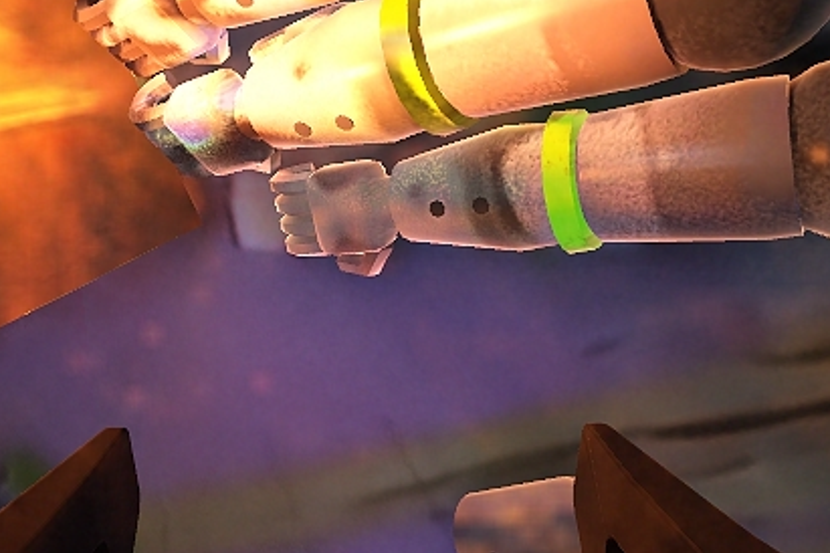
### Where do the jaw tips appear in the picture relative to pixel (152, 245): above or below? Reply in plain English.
In the picture, the jaw tips are below pixel (152, 245).

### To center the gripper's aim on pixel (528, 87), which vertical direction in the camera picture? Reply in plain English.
Up.

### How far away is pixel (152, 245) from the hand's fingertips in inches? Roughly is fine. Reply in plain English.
The gap is 6 inches.

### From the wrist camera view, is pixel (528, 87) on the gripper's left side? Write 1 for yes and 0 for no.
0

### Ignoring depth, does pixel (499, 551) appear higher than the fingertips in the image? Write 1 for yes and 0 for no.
0.

